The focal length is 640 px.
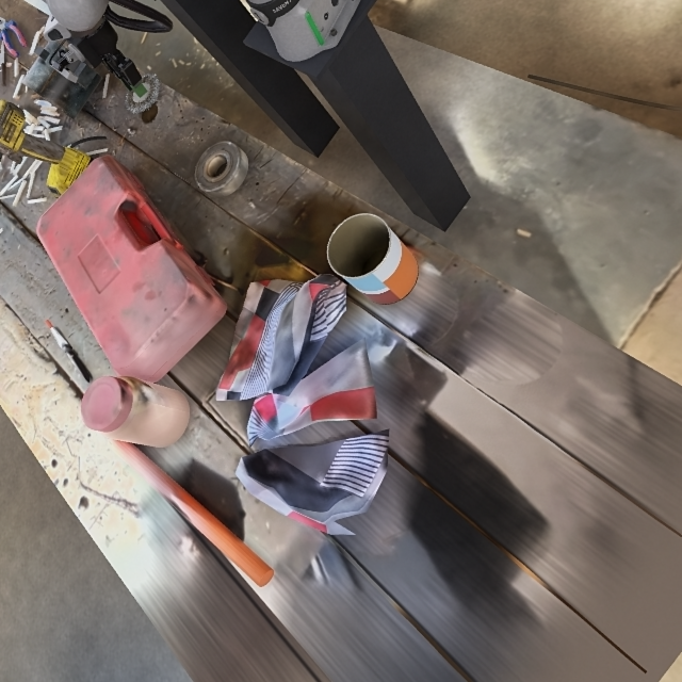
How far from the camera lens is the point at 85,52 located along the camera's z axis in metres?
1.310

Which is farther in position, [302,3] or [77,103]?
[77,103]

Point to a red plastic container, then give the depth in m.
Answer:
[124, 272], 1.210 m

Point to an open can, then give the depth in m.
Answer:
(350,257), 1.041 m

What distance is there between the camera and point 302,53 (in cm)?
127.2

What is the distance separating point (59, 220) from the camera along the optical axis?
134.4 centimetres

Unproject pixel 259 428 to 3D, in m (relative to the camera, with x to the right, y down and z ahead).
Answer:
(-0.132, 0.142, 1.038)

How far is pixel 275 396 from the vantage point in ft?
3.473

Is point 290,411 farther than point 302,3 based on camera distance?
No

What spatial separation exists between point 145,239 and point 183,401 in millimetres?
327

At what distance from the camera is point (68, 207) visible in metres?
1.341

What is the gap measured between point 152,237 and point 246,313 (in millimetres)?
280

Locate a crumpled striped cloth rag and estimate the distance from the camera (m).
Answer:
[272, 327], 1.094 m

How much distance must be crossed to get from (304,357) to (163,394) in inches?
11.06

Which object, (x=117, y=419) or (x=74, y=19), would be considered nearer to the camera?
(x=117, y=419)

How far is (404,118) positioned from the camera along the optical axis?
1592 millimetres

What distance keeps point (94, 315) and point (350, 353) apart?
0.523 m

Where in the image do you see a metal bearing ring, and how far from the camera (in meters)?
(225,187), 1.247 meters

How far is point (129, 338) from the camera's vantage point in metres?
1.154

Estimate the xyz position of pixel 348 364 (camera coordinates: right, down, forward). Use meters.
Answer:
(0.013, 0.038, 1.005)

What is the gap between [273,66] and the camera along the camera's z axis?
199.1 centimetres

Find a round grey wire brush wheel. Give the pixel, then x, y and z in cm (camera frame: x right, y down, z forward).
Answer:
[133, 103], at (-47.4, -54.2, 146.8)

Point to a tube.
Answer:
(203, 522)
